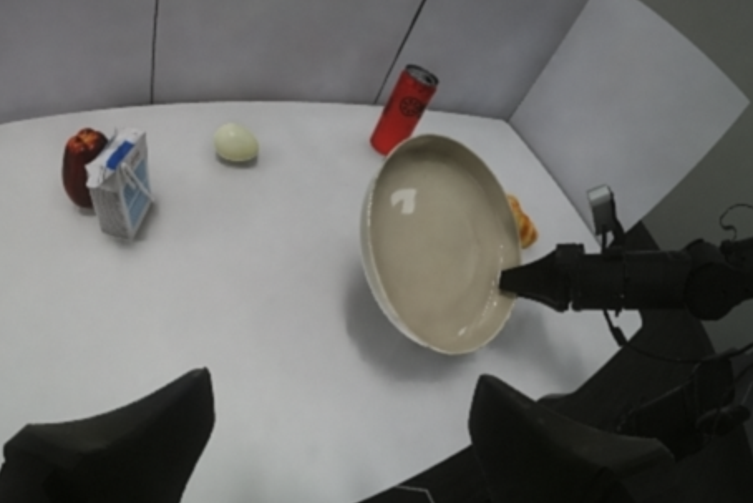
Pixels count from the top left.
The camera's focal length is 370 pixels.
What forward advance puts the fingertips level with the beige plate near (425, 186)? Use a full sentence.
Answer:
Ignoring sideways offset, the beige plate near (425, 186) is ahead of the fingertips along the approach axis by 10.3 inches.
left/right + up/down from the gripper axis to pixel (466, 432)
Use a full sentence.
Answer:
Move the gripper 5.3 inches to the right and 7.7 inches down.
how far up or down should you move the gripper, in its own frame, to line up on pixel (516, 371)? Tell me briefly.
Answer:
You'd move 6.5 inches down.
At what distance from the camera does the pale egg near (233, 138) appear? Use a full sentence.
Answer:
Along the camera's viewing axis, the pale egg near (233, 138) is 17.5 inches out.
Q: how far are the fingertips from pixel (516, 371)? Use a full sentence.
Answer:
The gap between the jaw tips and pixel (516, 371) is about 15.6 inches.
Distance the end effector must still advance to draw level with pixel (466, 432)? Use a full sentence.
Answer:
For the fingertips to be even with pixel (466, 432), the arm must advance 8.2 inches.
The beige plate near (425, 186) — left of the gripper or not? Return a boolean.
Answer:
False
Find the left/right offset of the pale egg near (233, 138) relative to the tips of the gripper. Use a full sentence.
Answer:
To line the gripper up with the pale egg near (233, 138), it needs to move 5.6 inches to the left.
